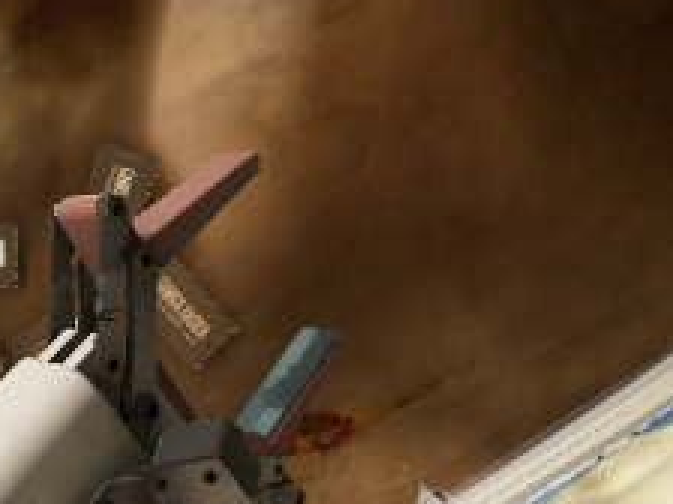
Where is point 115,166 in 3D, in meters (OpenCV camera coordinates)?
(-0.186, -0.070, 0.603)

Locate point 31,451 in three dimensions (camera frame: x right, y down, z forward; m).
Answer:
(-0.082, 0.052, 0.181)

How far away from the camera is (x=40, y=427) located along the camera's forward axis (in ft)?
0.609

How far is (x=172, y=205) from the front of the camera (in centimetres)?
24.7

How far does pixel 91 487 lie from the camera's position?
19.5cm

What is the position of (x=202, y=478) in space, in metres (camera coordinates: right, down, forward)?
(-0.037, 0.061, 0.194)

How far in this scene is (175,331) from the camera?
1.927 ft

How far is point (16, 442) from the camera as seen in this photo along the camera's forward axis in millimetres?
181

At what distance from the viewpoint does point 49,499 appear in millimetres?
183

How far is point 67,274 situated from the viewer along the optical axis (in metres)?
0.229

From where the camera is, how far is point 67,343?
0.719 ft

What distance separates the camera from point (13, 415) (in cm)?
18.8
